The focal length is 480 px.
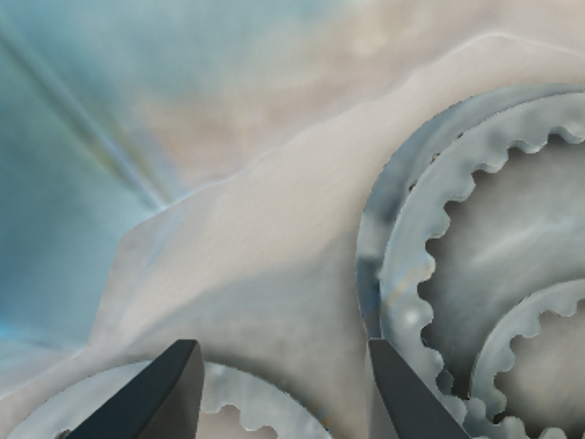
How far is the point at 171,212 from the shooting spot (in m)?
0.153

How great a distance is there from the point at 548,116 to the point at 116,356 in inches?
5.67

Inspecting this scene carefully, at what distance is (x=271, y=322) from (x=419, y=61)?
93 millimetres

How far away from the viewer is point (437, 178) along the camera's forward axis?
0.138 m

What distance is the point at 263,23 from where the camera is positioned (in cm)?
11.7

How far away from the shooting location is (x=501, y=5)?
156 millimetres

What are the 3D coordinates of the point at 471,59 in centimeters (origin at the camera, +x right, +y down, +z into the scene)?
(5.9, -4.9, 16.4)

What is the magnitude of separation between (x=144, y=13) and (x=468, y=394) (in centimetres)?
11.7

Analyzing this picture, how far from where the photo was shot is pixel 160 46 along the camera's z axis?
4.15 inches

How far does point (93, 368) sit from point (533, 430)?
0.127 meters

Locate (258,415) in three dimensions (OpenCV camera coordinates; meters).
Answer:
(-0.009, 0.055, 0.125)

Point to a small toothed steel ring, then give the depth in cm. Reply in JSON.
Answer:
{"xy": [502, 333], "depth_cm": 12.8}

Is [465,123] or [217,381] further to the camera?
[465,123]

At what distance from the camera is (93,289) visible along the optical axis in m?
0.141

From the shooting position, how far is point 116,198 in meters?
0.138

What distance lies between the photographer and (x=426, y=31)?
0.149 metres
